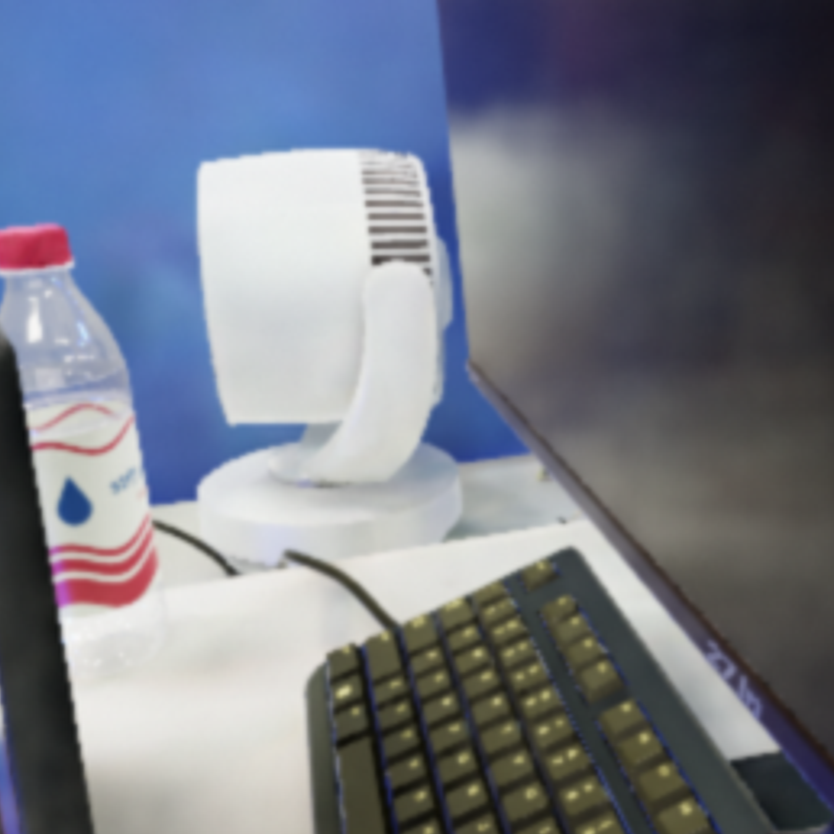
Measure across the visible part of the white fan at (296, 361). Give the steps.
Real size ≈ 15.0 cm
Opposite edges: (213, 365), (442, 355)
Size in the image = √((442 - 213)² + (365 - 355)²) = 229 px
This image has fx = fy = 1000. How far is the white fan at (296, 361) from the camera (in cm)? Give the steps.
Depth = focal length · real size / size in the image = 1000 · 15.0 / 229 = 65.5 cm
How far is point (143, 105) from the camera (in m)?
0.798
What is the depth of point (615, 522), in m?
0.313
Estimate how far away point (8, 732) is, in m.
0.098
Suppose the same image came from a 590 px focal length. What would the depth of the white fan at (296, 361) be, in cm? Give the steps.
Depth = focal length · real size / size in the image = 590 · 15.0 / 229 = 38.6 cm
